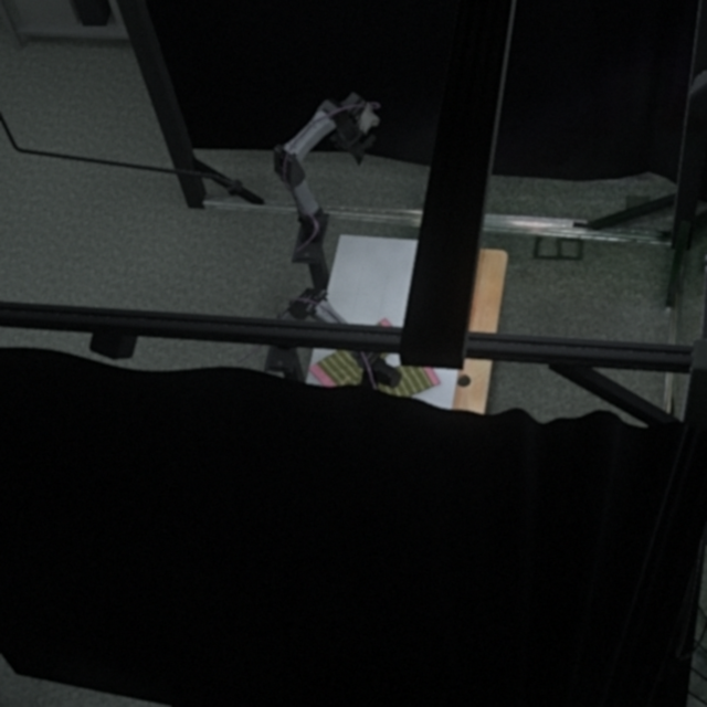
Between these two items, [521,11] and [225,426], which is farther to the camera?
[521,11]

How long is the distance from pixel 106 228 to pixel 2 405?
2818 mm

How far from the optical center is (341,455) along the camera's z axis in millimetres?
2849

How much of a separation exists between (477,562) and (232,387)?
78.2 cm

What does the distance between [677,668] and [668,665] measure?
2.05 inches

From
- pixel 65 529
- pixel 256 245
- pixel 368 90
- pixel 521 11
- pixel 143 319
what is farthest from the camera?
pixel 256 245

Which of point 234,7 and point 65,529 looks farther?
point 234,7

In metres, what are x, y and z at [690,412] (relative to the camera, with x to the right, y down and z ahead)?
(0.670, 0.117, 2.628)

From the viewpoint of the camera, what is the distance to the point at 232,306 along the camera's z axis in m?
5.384

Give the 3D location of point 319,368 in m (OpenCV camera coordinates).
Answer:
(-0.112, 0.050, 4.414)

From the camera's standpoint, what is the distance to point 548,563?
307.9 centimetres

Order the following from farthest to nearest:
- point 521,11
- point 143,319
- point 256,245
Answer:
point 256,245, point 521,11, point 143,319

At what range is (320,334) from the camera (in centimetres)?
264.9

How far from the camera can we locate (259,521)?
322.2cm

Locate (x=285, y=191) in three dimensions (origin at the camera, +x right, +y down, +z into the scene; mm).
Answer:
(-292, -697, 5694)

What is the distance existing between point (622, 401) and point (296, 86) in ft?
9.520

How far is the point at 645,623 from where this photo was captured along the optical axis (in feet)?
10.449

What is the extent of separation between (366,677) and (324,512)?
1.004 meters

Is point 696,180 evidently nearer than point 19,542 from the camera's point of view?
No

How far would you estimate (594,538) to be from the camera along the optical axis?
3.005 m

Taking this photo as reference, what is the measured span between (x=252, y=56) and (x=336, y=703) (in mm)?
2474

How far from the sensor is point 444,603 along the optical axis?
11.088ft

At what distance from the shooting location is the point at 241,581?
11.387 feet
